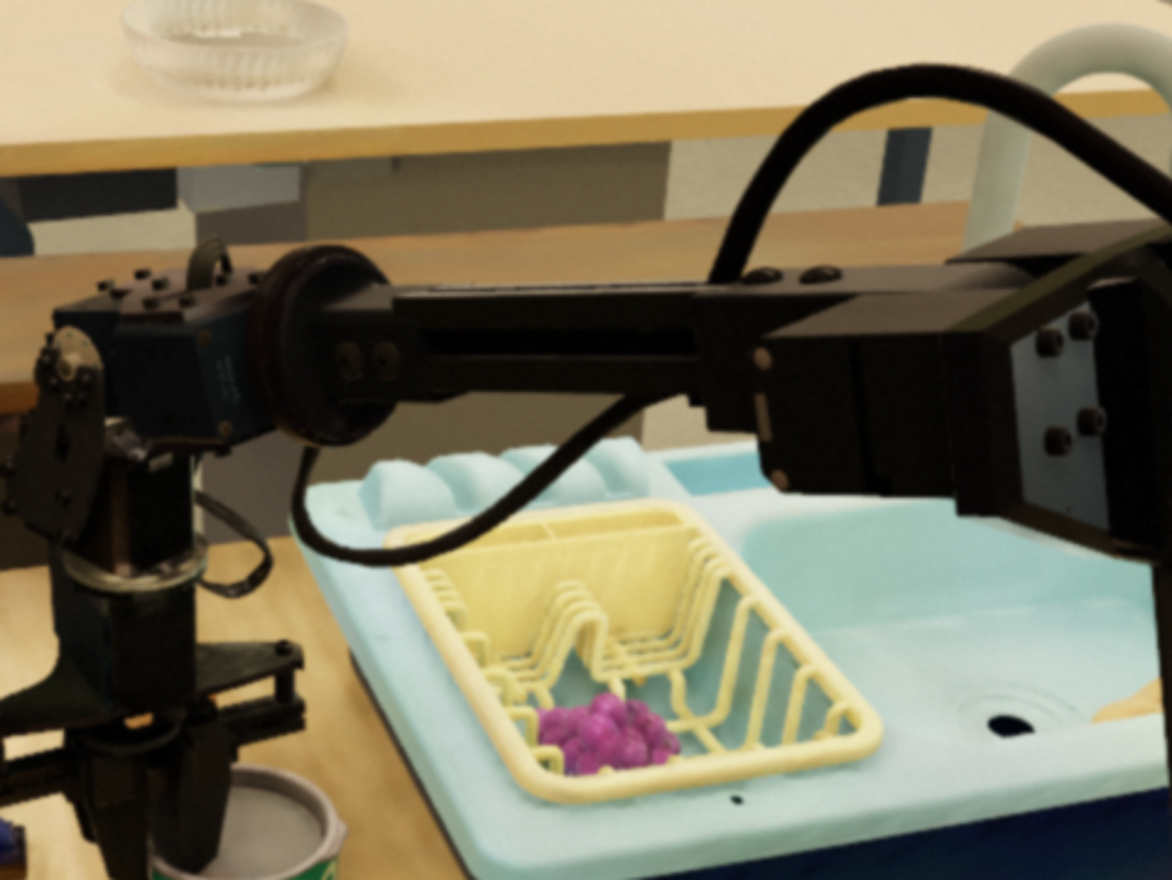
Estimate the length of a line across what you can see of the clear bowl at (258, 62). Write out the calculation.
True size: about 16.5 cm
Edge pixels: (127, 45), (345, 45)
Size in pixels = 345 - 127 = 218 px
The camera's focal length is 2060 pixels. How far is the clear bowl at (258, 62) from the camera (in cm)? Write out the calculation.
Distance = focal length * true size / size in pixels = 2060 * 16.5 / 218 = 155.9 cm
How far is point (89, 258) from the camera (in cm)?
97.1
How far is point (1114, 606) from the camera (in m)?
0.903
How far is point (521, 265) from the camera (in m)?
1.005
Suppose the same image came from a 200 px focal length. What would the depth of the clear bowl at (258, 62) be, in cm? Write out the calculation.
Distance = focal length * true size / size in pixels = 200 * 16.5 / 218 = 15.1 cm
